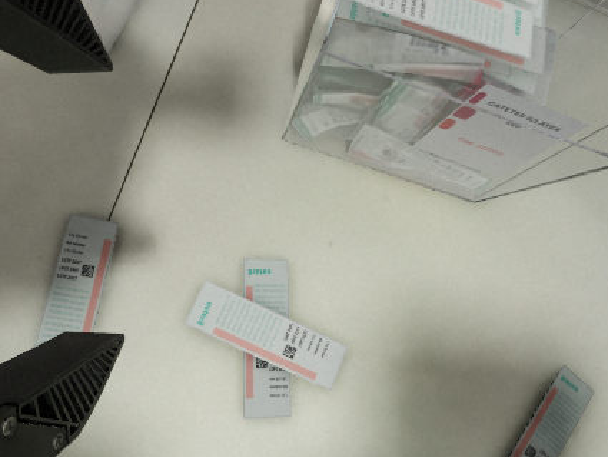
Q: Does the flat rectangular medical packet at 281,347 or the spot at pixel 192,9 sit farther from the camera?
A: The spot at pixel 192,9
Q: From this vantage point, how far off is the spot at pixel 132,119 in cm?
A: 34.7 cm
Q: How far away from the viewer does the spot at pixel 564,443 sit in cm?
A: 34.9 cm
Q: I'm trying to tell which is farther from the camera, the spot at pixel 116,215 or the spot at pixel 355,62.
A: The spot at pixel 116,215
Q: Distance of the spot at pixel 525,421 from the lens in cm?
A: 35.6 cm
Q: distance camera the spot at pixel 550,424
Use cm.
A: 35.1 cm
